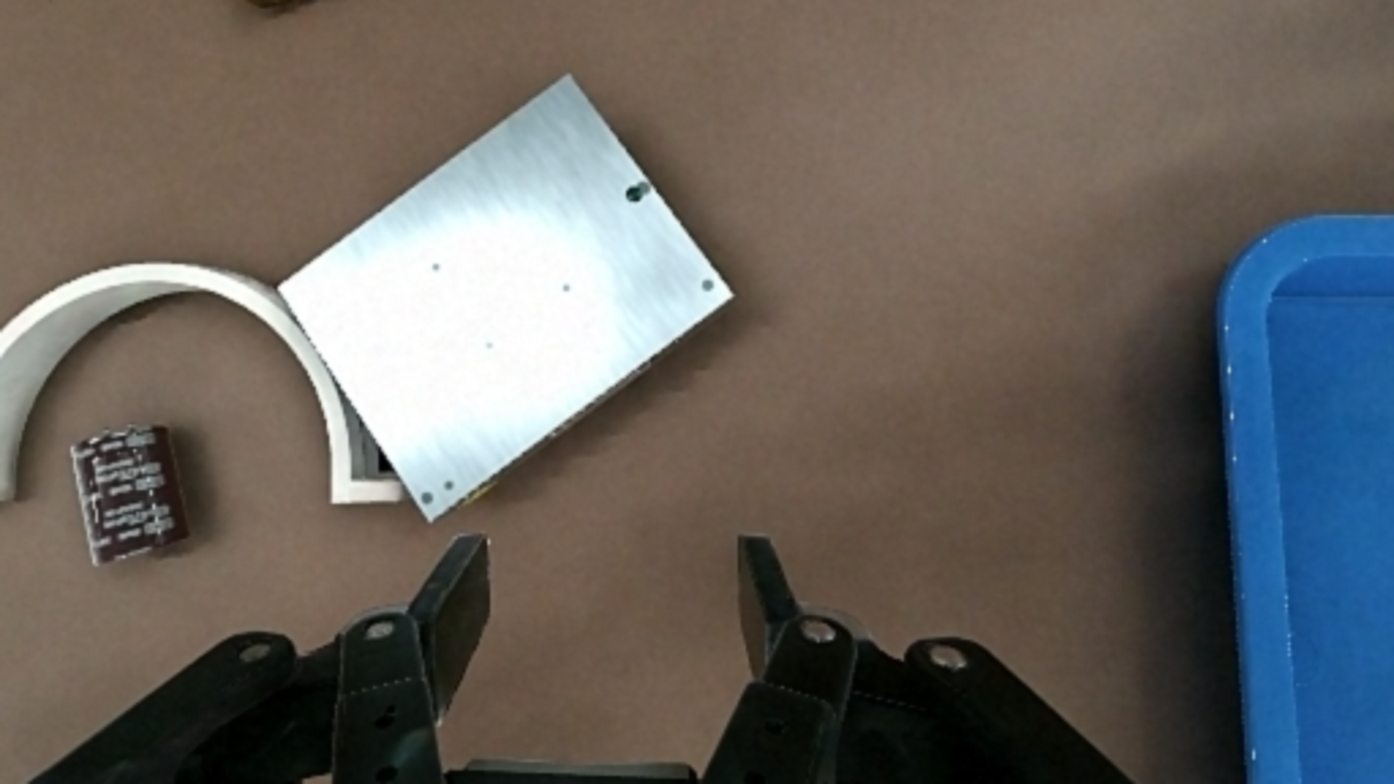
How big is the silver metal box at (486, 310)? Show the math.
Real size ≈ 12.8 cm
Endpoints: (355, 407), (654, 188)
Size in pixels = √((654 - 355)² + (407 - 188)²) = 371 px
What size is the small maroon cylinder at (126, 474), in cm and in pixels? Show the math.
Real size ≈ 4.5 cm
Endpoints: (118, 432), (142, 552)
Size in pixels = √((142 - 118)² + (552 - 432)²) = 122 px
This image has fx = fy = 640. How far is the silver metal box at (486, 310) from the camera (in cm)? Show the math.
Depth = focal length · real size / size in pixels = 640 · 12.8 / 371 = 22.1 cm
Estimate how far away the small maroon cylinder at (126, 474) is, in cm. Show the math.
Depth = focal length · real size / size in pixels = 640 · 4.5 / 122 = 23.6 cm
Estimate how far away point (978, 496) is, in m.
0.245
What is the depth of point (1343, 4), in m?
0.255
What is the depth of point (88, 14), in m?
0.283
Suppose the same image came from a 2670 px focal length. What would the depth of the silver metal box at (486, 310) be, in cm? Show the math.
Depth = focal length · real size / size in pixels = 2670 · 12.8 / 371 = 92.1 cm
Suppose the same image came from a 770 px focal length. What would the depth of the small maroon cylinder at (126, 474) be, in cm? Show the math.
Depth = focal length · real size / size in pixels = 770 · 4.5 / 122 = 28.4 cm
